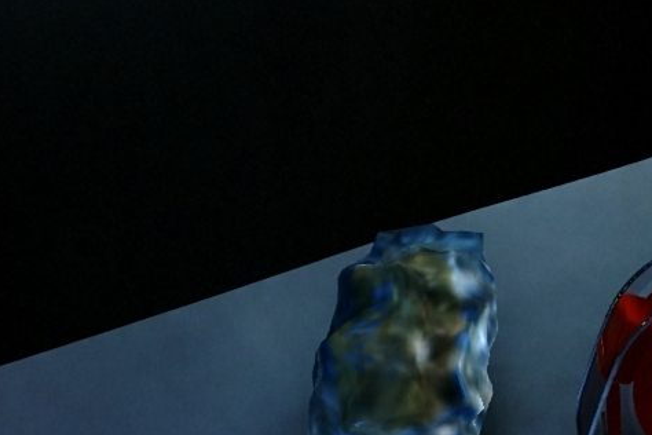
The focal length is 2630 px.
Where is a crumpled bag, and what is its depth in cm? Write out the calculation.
Position in the image: (394, 430)
Opposite edges: (315, 356), (486, 370)
Span in pixels = sqrt((486 - 315)^2 + (370 - 356)^2) = 172 px
Physical span: about 4.2 cm
Depth = focal length * physical span / span in pixels = 2630 * 4.2 / 172 = 64.2 cm
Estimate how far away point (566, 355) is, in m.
0.685
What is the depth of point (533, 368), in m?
0.681
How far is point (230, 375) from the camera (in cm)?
68.6
